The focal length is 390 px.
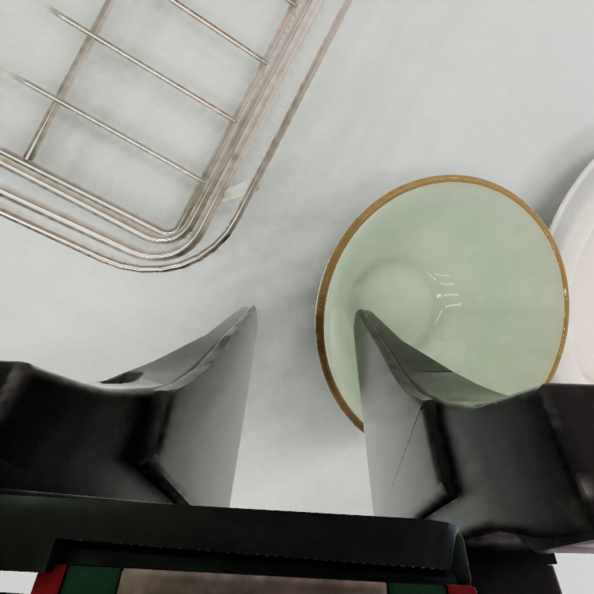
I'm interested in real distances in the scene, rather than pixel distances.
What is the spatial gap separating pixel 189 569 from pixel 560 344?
0.20 m

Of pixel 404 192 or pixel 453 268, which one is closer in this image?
pixel 404 192

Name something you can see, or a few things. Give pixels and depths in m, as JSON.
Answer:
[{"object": "silver wire dish rack", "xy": [199, 200], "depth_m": 0.145}]

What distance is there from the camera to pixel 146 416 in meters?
0.06

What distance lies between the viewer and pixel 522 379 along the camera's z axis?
187 millimetres

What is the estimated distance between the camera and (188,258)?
0.09 meters

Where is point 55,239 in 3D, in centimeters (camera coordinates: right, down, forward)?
(-5.0, -1.2, 8.1)

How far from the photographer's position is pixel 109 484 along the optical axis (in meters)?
0.05

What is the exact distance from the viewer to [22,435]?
0.04 metres

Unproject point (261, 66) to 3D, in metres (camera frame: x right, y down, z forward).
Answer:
(-0.016, -0.102, 0.173)

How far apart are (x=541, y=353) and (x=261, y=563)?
0.20 metres

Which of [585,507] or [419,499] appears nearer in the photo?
[585,507]

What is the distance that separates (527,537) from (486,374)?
17.6cm

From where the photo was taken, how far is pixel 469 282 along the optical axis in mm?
210

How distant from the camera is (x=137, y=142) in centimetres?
16.0

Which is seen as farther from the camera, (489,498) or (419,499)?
(419,499)

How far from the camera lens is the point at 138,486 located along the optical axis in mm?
63

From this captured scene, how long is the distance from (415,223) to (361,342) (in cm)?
8.8
